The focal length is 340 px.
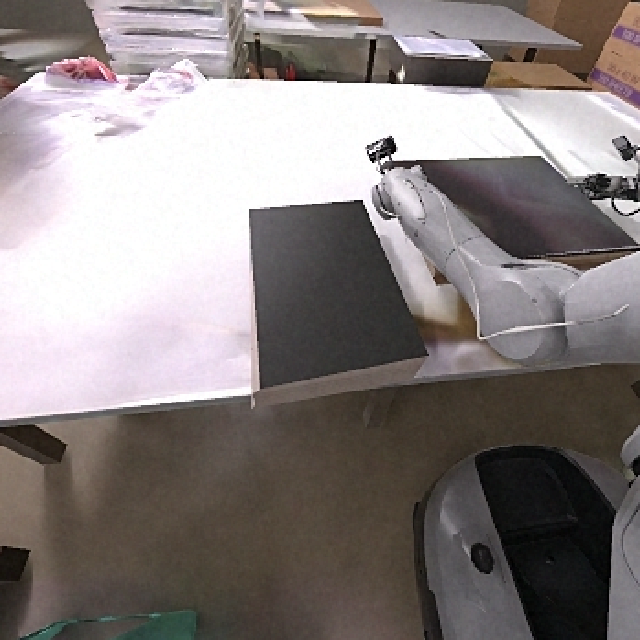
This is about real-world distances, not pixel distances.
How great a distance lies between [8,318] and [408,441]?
45.99 inches

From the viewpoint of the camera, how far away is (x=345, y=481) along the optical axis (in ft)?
4.201

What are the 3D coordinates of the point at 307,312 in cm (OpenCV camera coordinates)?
(-1.5, -3.2, 57.7)

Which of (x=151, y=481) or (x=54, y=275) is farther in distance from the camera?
(x=151, y=481)

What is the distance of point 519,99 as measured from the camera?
1.192 m

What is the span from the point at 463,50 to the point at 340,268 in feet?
4.518

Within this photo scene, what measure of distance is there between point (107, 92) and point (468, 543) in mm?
1673

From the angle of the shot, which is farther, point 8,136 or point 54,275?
point 8,136

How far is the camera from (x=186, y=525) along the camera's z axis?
1.227 meters

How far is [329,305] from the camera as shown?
585mm

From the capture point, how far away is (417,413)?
4.532 ft

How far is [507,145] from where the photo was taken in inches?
38.92

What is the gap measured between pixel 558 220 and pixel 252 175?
78.7 centimetres

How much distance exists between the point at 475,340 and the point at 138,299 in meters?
0.620

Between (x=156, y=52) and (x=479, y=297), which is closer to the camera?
(x=479, y=297)

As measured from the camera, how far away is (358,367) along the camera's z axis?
534 millimetres

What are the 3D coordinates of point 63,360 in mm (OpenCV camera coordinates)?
(-395, 37, 602)

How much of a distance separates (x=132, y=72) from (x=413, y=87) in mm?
1180

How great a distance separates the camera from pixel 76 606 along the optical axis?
115.1cm

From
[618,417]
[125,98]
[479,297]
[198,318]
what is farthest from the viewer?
[618,417]

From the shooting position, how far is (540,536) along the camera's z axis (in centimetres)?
109.8

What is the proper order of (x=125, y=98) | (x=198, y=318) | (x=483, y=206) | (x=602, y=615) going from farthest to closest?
(x=125, y=98), (x=602, y=615), (x=483, y=206), (x=198, y=318)

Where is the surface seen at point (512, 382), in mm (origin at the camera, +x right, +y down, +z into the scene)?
(793, 198, 1443)
